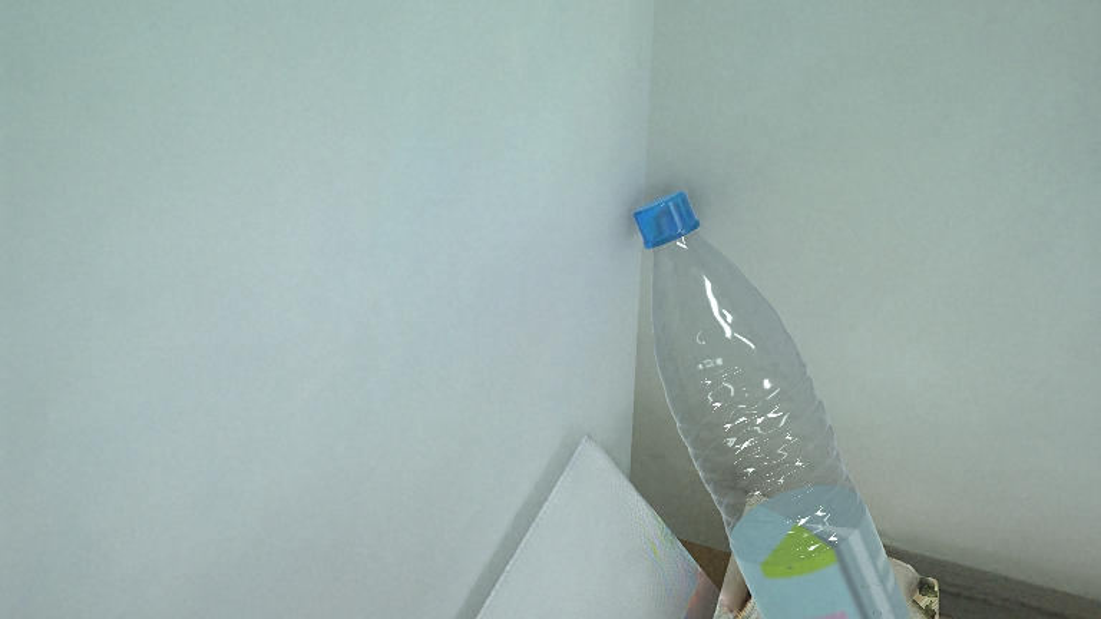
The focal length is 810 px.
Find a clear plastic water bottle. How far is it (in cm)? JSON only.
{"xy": [789, 500], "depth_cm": 43.0}
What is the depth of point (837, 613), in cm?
43.9
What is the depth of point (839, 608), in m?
0.44
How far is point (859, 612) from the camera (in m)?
0.44
